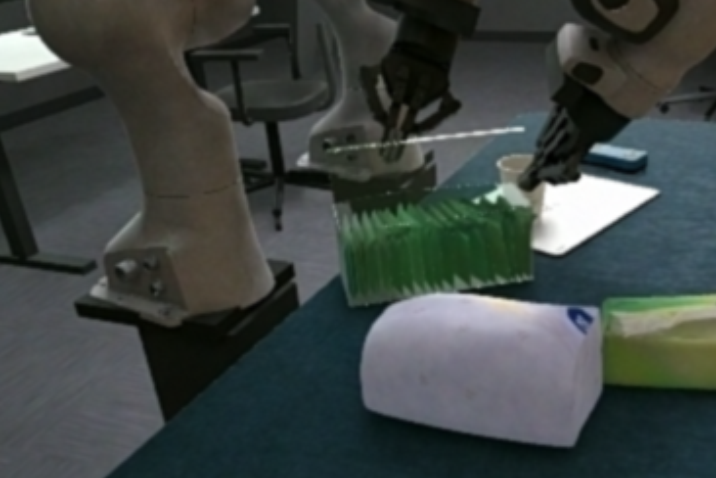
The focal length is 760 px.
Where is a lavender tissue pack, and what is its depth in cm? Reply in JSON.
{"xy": [470, 337], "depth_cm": 64.9}
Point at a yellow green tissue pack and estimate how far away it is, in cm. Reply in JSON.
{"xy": [699, 355], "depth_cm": 72.1}
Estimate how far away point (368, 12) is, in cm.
120.4
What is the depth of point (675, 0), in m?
0.734
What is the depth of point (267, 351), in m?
0.836
